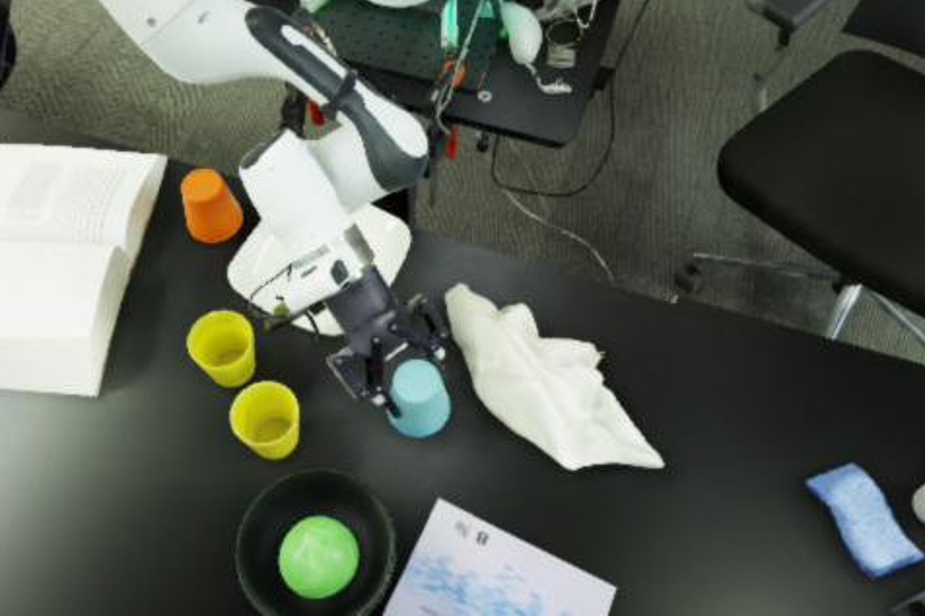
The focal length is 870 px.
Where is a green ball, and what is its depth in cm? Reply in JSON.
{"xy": [309, 558], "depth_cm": 87.7}
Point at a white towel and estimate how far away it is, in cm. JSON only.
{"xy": [568, 387], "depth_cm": 102.7}
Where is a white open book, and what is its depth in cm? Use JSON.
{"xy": [51, 257], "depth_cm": 111.4}
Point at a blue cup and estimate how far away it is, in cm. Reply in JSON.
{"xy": [412, 385], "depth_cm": 100.6}
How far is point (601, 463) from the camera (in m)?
1.028
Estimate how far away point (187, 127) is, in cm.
226.2
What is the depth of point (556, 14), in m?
1.281
